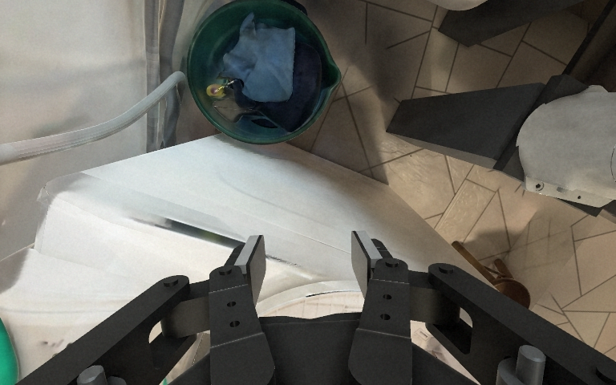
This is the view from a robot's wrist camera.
**please estimate depth for the light blue cloth @ (258, 70)**
I'd estimate 71.5cm.

**What's the camera's distance to the surface at (14, 369)?**
Looks like 26.8cm.

**Say the depth of the inlet hose @ (64, 142).**
29.8cm.

**What distance separates the inlet hose @ (64, 142) from the light blue cloth @ (258, 70)?**
Estimated: 50.7cm.

**How big is the depth gap between the surface at (390, 40) and the surface at (195, 176)?**
That's about 65.7cm.

**how far away is the surface at (269, 179) from the camera in this shot**
About 59.7cm.

**What's the camera's distance to the surface at (533, 55)?**
It's roughly 111.9cm from the lens.

